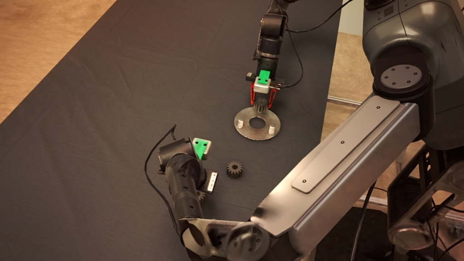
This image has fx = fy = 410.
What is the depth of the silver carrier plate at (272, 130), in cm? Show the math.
Real size ~ 13.6 cm
Edge pixels: (234, 121), (279, 128)
Size in the image = sqrt((279 - 234)**2 + (128 - 121)**2) = 46 px
Depth = focal length * real size / size in the image = 410 * 13.6 / 46 = 121.2 cm
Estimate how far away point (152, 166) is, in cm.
110.3
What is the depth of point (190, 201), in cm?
64.5
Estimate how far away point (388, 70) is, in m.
0.662
